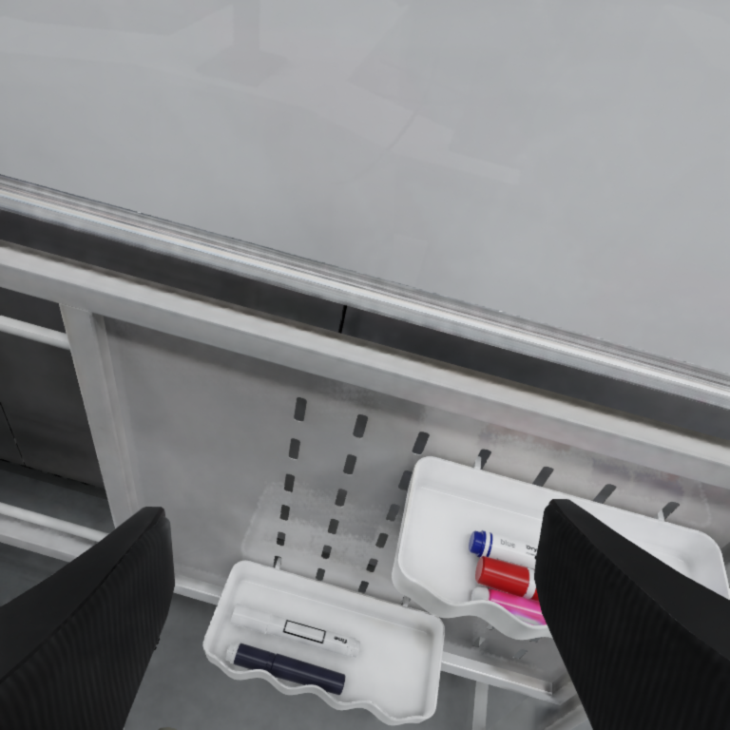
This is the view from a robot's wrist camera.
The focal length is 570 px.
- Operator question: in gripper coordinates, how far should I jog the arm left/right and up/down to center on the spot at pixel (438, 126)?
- 0.033 m to the right and 0.092 m up
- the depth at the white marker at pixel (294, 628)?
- about 0.494 m
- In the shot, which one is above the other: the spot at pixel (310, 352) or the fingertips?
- the spot at pixel (310, 352)
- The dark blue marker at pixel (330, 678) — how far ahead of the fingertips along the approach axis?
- about 0.262 m
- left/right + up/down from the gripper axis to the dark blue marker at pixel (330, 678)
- 0.023 m to the left and 0.322 m down
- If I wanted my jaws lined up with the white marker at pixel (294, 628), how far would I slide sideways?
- 0.055 m to the left
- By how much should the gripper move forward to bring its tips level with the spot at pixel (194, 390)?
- about 0.247 m
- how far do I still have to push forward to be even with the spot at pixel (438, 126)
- about 0.137 m
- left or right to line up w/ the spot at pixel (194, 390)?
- left
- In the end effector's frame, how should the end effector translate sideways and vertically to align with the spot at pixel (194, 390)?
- 0.106 m to the left and 0.060 m down
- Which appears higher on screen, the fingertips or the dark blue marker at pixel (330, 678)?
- the fingertips
